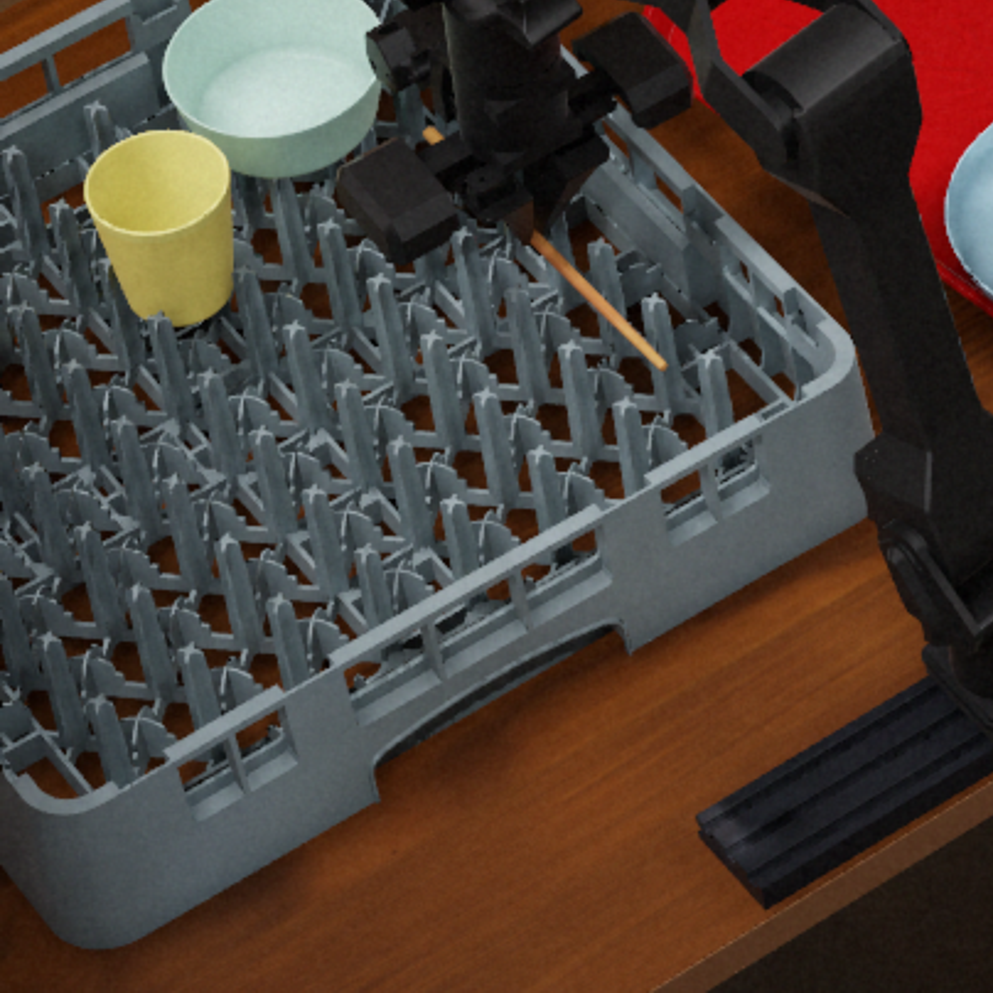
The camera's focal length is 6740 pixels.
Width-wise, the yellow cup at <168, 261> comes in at 0.07 m.
